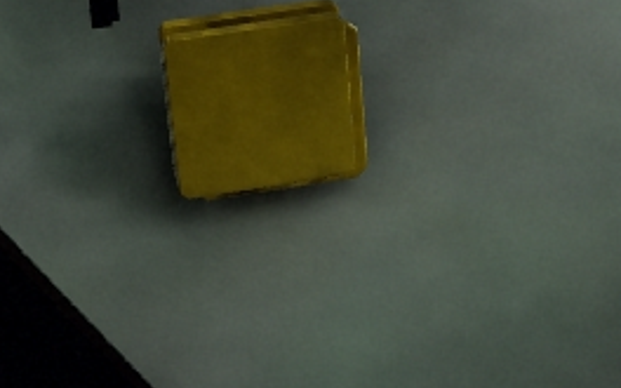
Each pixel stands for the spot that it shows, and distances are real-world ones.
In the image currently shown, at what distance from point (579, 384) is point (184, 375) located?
0.10 meters

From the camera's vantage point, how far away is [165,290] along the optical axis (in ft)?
2.46

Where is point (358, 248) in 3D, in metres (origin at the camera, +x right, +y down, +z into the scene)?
(0.013, 0.014, 0.758)

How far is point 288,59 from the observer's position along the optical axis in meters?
0.74

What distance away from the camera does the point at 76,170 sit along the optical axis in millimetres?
766

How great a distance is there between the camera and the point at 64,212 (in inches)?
29.93

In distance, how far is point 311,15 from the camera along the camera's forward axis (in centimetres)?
73.7

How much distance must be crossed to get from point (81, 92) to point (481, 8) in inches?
4.49

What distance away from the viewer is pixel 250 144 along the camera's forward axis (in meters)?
0.75

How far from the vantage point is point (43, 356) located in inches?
61.63

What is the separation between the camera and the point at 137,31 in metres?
0.79

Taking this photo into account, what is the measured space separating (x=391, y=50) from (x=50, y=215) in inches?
4.15

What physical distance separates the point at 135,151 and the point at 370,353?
3.39 inches

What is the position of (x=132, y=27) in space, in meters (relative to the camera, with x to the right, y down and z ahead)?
(-0.049, -0.046, 0.786)

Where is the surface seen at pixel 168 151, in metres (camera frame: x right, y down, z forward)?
(-0.038, -0.011, 0.769)

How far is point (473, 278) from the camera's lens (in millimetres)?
755

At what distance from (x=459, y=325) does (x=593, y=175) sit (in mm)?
59
